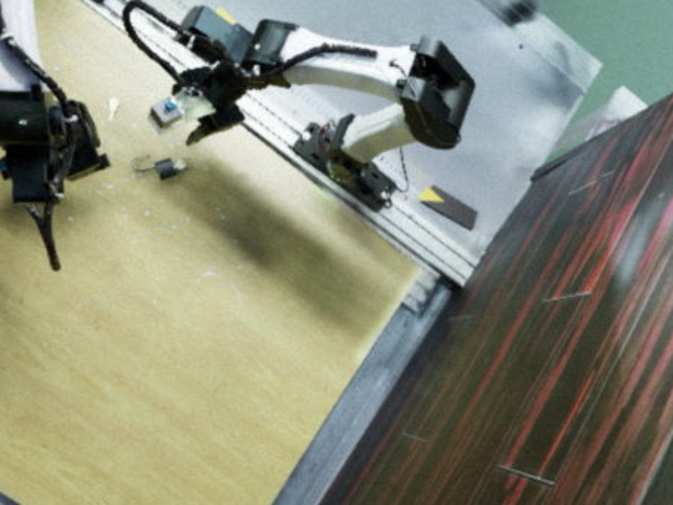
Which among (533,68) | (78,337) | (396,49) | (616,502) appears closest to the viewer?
(616,502)

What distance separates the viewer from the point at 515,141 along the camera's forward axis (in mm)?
1300

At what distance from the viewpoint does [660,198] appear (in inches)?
28.68

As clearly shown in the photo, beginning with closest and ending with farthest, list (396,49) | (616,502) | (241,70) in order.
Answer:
(616,502) → (396,49) → (241,70)

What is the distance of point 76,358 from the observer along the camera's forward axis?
3.487ft

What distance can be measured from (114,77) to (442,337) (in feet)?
2.390

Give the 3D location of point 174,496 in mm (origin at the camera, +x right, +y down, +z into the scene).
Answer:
(-258, 392, 1060)

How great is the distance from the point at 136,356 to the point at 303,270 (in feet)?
1.020

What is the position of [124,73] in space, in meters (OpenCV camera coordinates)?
(-0.367, -0.312, 1.153)

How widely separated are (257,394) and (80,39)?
26.87 inches

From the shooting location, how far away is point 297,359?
3.734 ft

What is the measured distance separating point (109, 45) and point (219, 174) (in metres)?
0.292

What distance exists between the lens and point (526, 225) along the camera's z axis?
43.94 inches

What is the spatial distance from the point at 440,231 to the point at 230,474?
57.1 centimetres

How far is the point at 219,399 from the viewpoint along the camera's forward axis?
109.9 cm

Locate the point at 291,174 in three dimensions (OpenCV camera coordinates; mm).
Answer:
(-81, -142, 1190)

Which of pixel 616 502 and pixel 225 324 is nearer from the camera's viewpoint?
pixel 616 502

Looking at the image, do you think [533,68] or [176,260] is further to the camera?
[533,68]

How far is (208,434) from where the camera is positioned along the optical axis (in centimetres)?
108.7

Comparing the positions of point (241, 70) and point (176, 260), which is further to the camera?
point (176, 260)

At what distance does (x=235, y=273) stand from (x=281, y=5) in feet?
1.699

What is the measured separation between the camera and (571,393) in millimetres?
641

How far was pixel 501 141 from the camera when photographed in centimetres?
129.2
